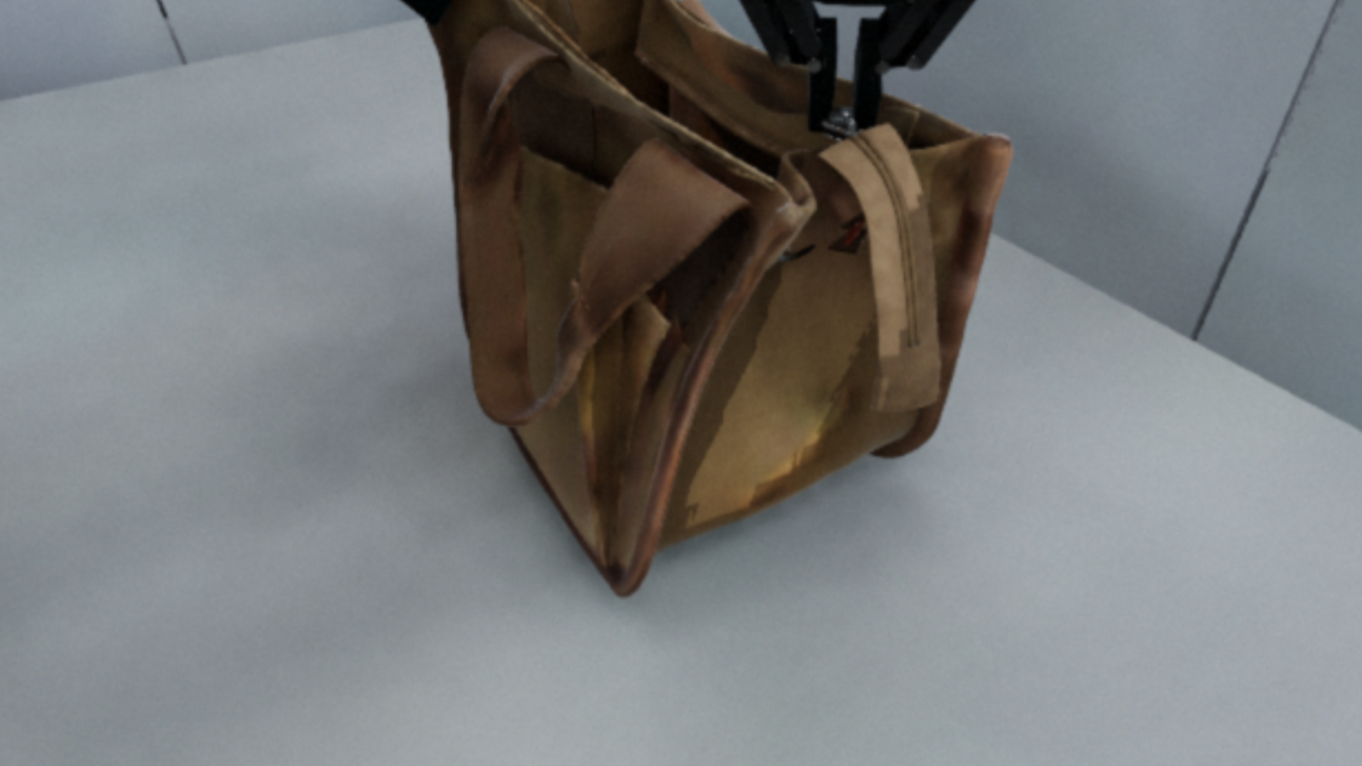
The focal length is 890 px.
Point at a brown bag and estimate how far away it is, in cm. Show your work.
Pixel: (800, 328)
Opposite edges: (458, 285), (992, 220)
Size in pixels = sqrt((992 - 458)^2 + (285 - 220)^2) = 538 px
Actual size ≈ 20.4 cm
Distance = focal length * actual size / size in pixels = 890 * 20.4 / 538 = 33.7 cm
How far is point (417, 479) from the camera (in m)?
0.439
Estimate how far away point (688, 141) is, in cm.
30.5
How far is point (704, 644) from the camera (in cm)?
37.2
